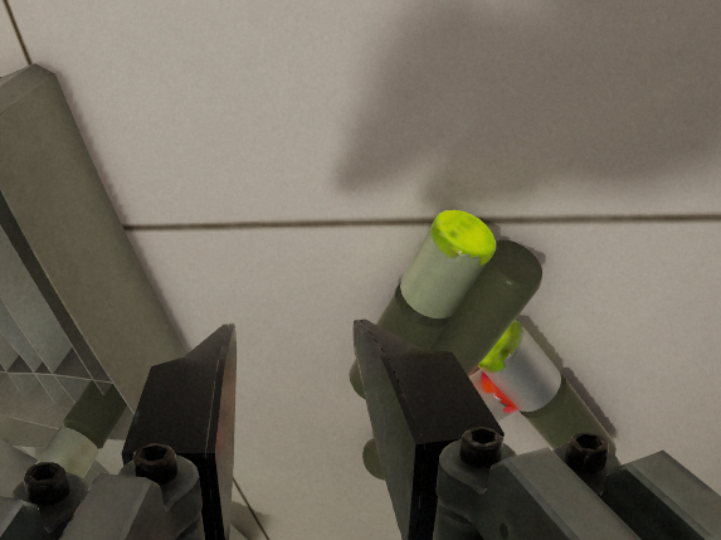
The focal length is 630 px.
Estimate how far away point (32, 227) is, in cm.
18.5
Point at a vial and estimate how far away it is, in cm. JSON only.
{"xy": [452, 244], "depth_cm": 16.4}
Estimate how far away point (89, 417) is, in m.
0.239
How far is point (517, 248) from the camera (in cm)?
17.5
